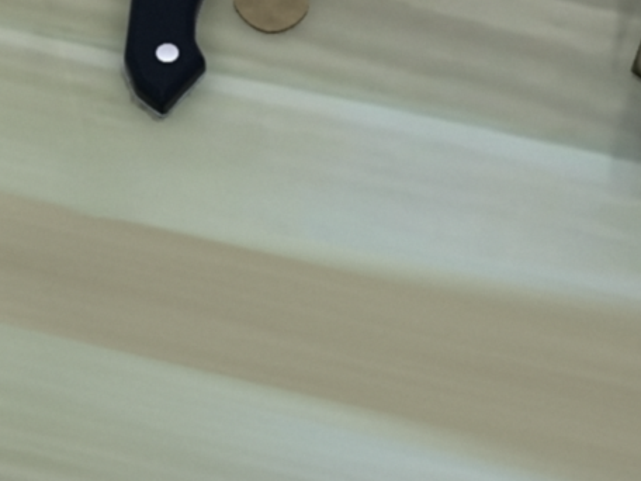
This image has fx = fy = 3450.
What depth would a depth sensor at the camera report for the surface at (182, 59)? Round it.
115 centimetres.

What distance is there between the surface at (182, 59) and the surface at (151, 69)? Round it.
1 centimetre.

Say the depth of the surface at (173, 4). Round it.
116 centimetres.

